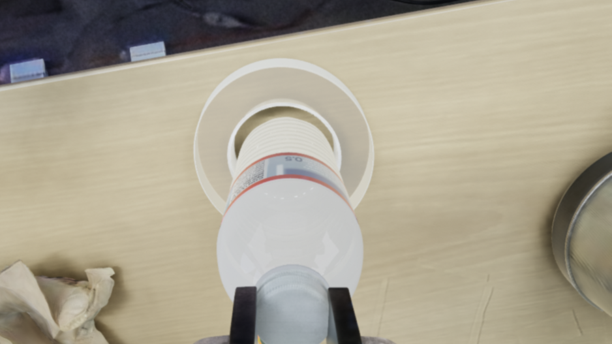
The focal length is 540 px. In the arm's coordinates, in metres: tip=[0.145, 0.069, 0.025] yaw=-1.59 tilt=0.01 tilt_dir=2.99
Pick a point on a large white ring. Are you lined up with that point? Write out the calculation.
Large white ring: pixel (212, 157)
Going straight down, the gripper lands at: (288, 226)
Offset right in the picture ≈ -0.051 m
Offset up in the picture ≈ -0.004 m
Picture right, in the arm's axes = (cos(yaw), sin(yaw)) = (cos(-1.59), sin(-1.59)) = (-0.019, -1.000)
Picture up, in the arm's axes = (-sin(yaw), cos(yaw)) = (1.000, -0.019)
Move = offset right * picture right + offset up * picture up = -0.051 * (-0.019, -1.000) + (-0.004) * (1.000, -0.019) = (-0.003, 0.051) m
Target = tip + move = (0.145, 0.069) + (-0.003, 0.051) = (0.142, 0.120) m
Distance to move = sqrt((-0.003)^2 + 0.051^2) = 0.051 m
Lined up (within 0.02 m)? 0.051 >= 0.02, so no
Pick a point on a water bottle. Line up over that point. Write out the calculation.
Water bottle: pixel (312, 231)
Going straight down, the gripper lands at: (288, 226)
Offset right in the picture ≈ 0.008 m
Offset up in the picture ≈ 0.021 m
Picture right, in the arm's axes = (cos(yaw), sin(yaw)) = (cos(-1.59), sin(-1.59)) = (-0.019, -1.000)
Picture up, in the arm's axes = (-sin(yaw), cos(yaw)) = (1.000, -0.019)
Move = offset right * picture right + offset up * picture up = 0.008 * (-0.019, -1.000) + 0.021 * (1.000, -0.019) = (0.021, -0.008) m
Target = tip + move = (0.145, 0.069) + (0.021, -0.008) = (0.166, 0.061) m
Distance to move = sqrt(0.021^2 + (-0.008)^2) = 0.022 m
Already lined up (within 0.02 m)? 0.022 >= 0.02, so no
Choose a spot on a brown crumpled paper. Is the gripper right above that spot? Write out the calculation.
Brown crumpled paper: pixel (61, 308)
Going straight down, the gripper lands at: (288, 226)
Offset right in the picture ≈ -0.168 m
Offset up in the picture ≈ -0.118 m
Picture right, in the arm's axes = (cos(yaw), sin(yaw)) = (cos(-1.59), sin(-1.59)) = (-0.019, -1.000)
Picture up, in the arm's axes = (-sin(yaw), cos(yaw)) = (1.000, -0.019)
Move = offset right * picture right + offset up * picture up = -0.168 * (-0.019, -1.000) + (-0.118) * (1.000, -0.019) = (-0.115, 0.170) m
Target = tip + move = (0.145, 0.069) + (-0.115, 0.170) = (0.030, 0.239) m
Distance to move = sqrt((-0.115)^2 + 0.170^2) = 0.205 m
Lined up (within 0.02 m)? 0.205 >= 0.02, so no
